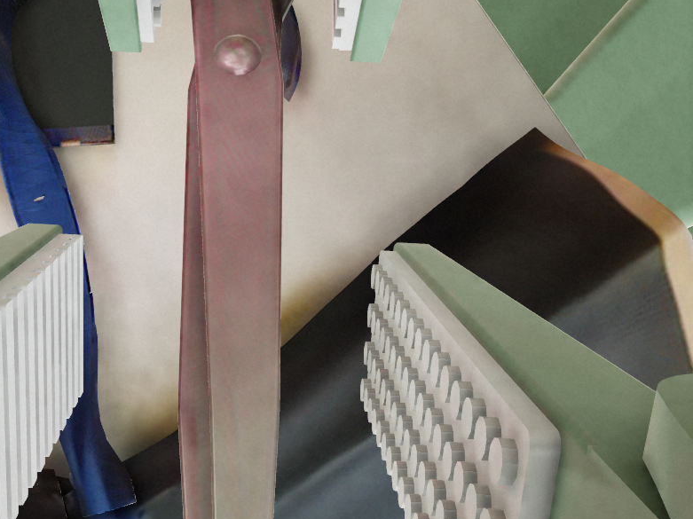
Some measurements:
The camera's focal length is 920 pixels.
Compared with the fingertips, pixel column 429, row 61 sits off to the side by 2.4 in to the right.
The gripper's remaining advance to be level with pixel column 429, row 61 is 7.6 in.
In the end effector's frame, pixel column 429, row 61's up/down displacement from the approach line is 1.5 in up.
